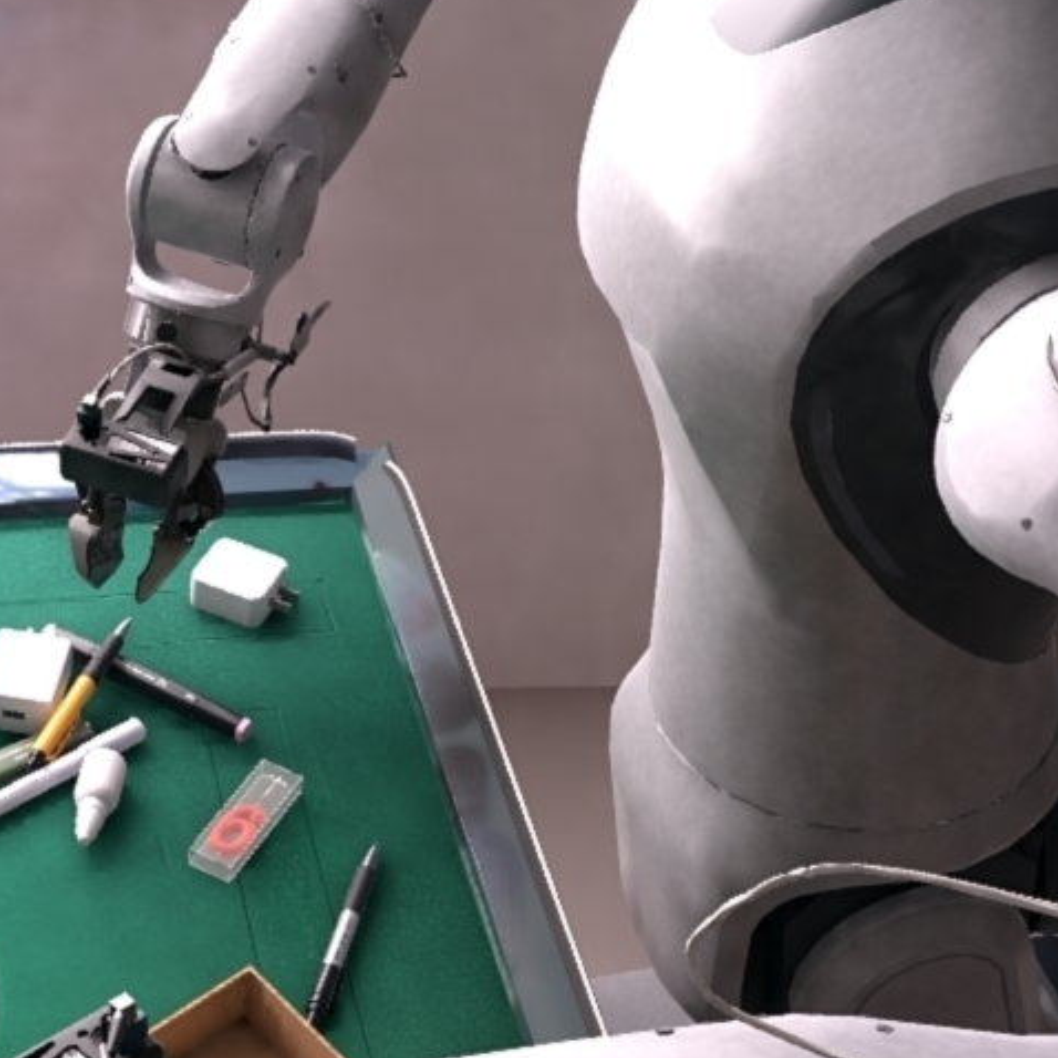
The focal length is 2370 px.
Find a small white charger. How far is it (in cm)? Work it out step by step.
Pixel: (231, 574)
Endpoints: (197, 567), (278, 597)
Apparent size = sqrt((278 - 197)**2 + (597 - 567)**2) = 86 px
True size ~ 5.8 cm
Depth = focal length * true size / apparent size = 2370 * 5.8 / 86 = 159.8 cm
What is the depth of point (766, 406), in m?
1.012
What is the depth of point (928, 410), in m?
1.301
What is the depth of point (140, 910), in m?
1.363
